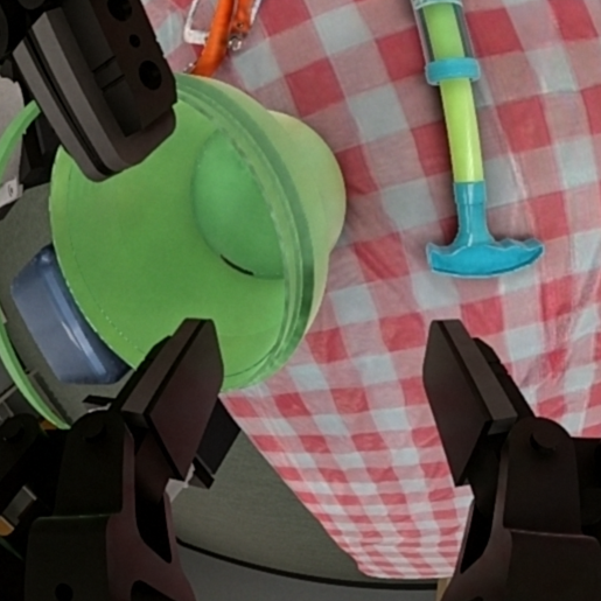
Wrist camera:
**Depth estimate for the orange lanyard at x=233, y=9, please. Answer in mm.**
162 mm.

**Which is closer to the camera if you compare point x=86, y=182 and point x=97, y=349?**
Point x=86, y=182.

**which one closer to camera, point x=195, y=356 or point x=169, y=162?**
Point x=195, y=356.

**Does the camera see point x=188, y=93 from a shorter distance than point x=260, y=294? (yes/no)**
Yes.

